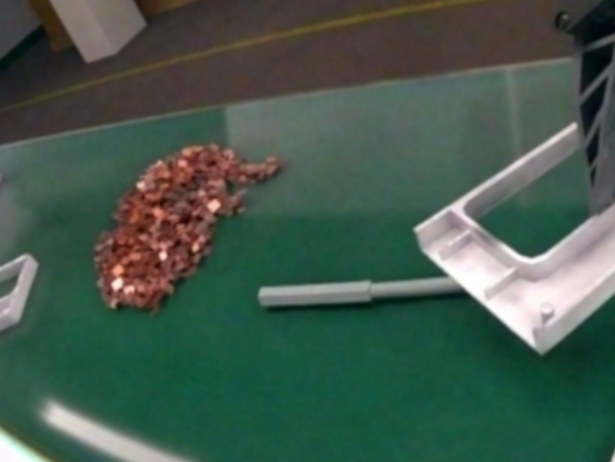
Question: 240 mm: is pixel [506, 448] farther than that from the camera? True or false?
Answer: false

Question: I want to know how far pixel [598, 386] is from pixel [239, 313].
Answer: ~177 mm

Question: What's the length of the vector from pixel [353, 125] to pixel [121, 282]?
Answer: Around 182 mm.

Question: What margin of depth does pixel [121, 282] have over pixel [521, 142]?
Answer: It's 68 mm farther away.

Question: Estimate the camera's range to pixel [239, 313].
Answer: I'd estimate 288 mm.

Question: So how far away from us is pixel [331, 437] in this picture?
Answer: I'd estimate 215 mm.

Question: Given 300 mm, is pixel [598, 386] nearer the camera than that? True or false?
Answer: true

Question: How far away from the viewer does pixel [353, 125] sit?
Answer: Looks like 361 mm.

